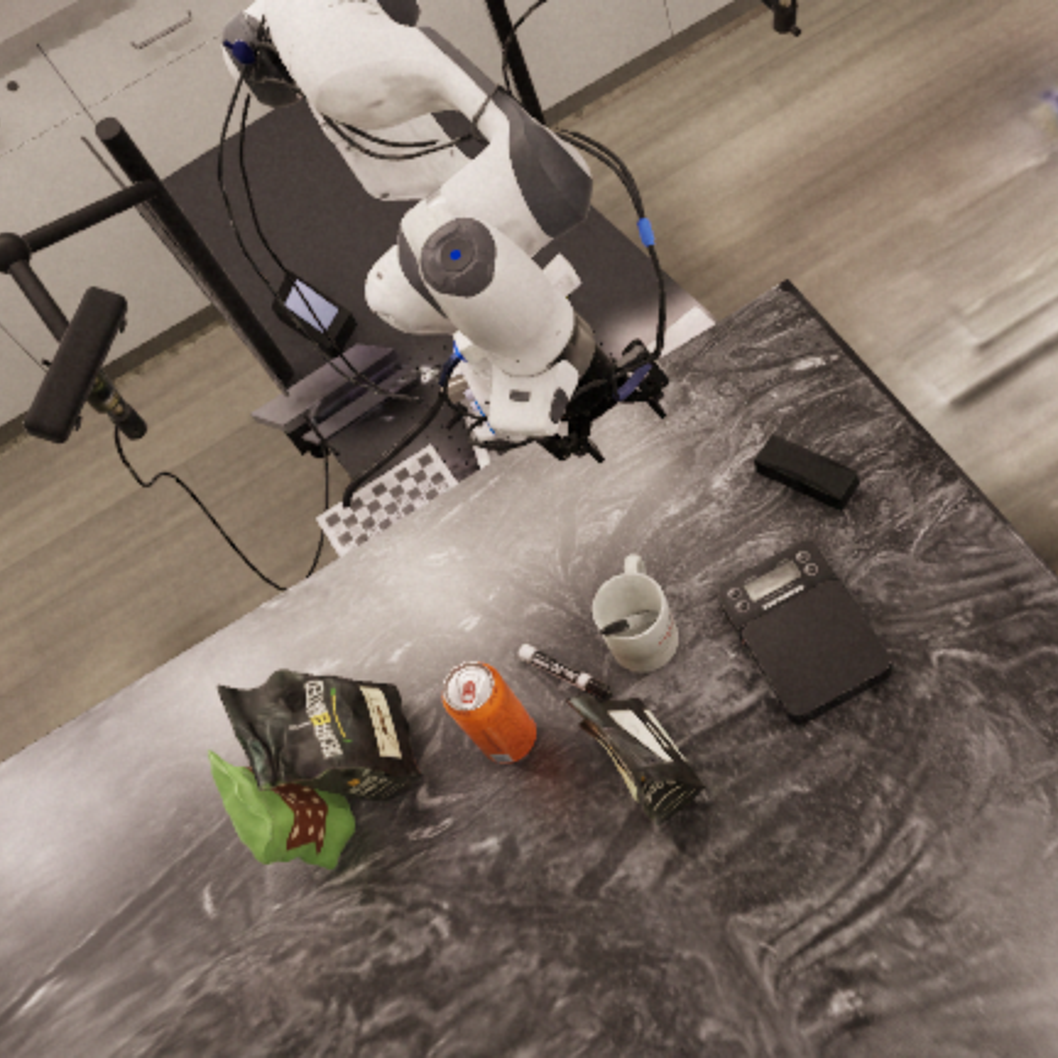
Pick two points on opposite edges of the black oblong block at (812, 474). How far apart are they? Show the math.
True size: about 12.5 cm
Edges: (760, 450), (854, 493)
Size in the image = sqrt((854 - 760)^2 + (493 - 450)^2) = 103 px
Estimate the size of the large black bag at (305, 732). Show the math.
True size: about 20.1 cm
Edges: (233, 725), (411, 743)
Size in the image = sqrt((411 - 233)^2 + (743 - 725)^2) = 179 px
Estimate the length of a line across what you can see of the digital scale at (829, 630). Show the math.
True size: about 13.0 cm
Edges: (754, 661), (854, 601)
Size in the image = sqrt((854 - 754)^2 + (661 - 601)^2) = 117 px
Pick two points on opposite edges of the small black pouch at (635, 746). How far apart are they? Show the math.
True size: about 14.1 cm
Edges: (602, 703), (682, 807)
Size in the image = sqrt((682 - 602)^2 + (807 - 703)^2) = 131 px
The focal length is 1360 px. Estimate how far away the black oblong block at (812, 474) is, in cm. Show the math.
Distance = focal length * true size / size in the image = 1360 * 12.5 / 103 = 165.0 cm
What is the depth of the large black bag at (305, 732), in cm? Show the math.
Distance = focal length * true size / size in the image = 1360 * 20.1 / 179 = 152.7 cm
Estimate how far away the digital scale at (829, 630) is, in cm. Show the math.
Distance = focal length * true size / size in the image = 1360 * 13.0 / 117 = 151.1 cm
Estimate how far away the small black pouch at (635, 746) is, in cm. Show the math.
Distance = focal length * true size / size in the image = 1360 * 14.1 / 131 = 146.4 cm
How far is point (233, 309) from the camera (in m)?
1.94
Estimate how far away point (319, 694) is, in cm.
146.8
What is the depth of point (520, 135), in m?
1.18
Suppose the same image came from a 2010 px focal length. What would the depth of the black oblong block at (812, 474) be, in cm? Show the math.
Distance = focal length * true size / size in the image = 2010 * 12.5 / 103 = 243.9 cm
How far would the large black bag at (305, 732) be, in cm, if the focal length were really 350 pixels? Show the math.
Distance = focal length * true size / size in the image = 350 * 20.1 / 179 = 39.3 cm
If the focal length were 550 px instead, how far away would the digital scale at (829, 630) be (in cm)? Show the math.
Distance = focal length * true size / size in the image = 550 * 13.0 / 117 = 61.1 cm
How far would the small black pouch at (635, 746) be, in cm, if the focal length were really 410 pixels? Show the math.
Distance = focal length * true size / size in the image = 410 * 14.1 / 131 = 44.1 cm
